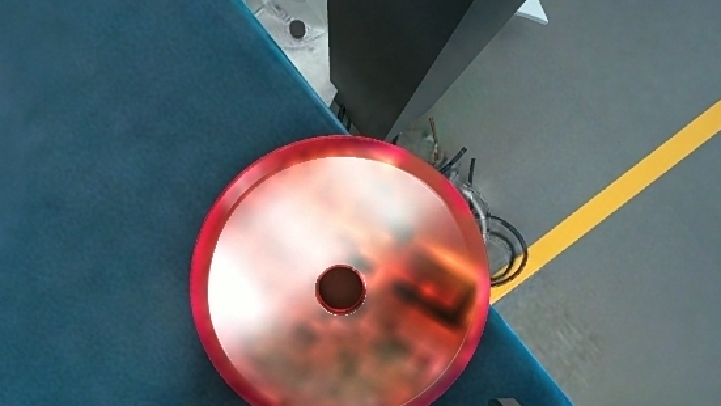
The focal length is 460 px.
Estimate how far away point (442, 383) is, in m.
0.15
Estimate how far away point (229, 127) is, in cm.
14.8
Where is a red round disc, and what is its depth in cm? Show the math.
Position in the image: (389, 314)
Endpoints: (190, 284), (490, 284)
Apparent span = 490 − 190 = 300 px
Physical span ≈ 9.7 cm
Distance = focal length × physical span / apparent span = 460 × 9.7 / 300 = 14.9 cm
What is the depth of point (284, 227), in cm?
14.4
